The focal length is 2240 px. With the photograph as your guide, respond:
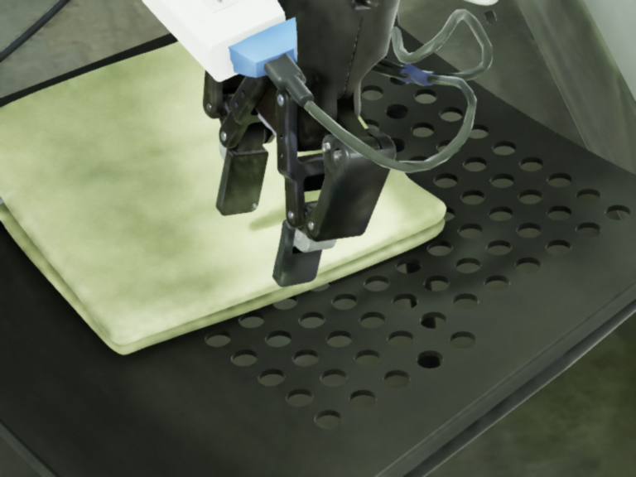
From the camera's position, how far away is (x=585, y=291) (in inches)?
45.36

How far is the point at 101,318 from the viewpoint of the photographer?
113.0cm

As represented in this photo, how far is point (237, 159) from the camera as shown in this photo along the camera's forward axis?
1133 mm

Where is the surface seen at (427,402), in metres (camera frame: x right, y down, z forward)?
(0.053, 0.080, 1.090)

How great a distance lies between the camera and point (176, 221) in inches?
46.75

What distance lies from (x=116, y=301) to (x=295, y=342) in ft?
0.306

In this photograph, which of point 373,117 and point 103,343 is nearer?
point 103,343

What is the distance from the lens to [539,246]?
1.185m

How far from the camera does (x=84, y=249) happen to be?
117.1cm

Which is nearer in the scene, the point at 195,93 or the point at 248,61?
the point at 248,61

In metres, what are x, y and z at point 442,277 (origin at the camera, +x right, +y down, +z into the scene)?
(0.065, 0.020, 1.171)

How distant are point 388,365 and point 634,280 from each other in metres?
0.143

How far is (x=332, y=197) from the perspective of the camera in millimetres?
1045

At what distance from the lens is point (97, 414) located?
1.136 metres

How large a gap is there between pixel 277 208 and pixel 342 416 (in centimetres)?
15.1

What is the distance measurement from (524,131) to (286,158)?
244 millimetres

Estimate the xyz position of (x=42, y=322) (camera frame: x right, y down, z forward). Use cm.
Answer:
(-14.5, 4.4, 117.6)

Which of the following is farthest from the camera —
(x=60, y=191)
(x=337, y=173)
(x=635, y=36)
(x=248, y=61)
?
(x=635, y=36)

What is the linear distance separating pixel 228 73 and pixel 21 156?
29.4 cm

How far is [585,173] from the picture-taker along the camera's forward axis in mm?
1236

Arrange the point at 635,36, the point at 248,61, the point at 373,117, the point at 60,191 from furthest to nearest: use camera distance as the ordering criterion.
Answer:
the point at 635,36, the point at 373,117, the point at 60,191, the point at 248,61

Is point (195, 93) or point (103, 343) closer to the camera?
point (103, 343)

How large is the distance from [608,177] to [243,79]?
22.0 cm
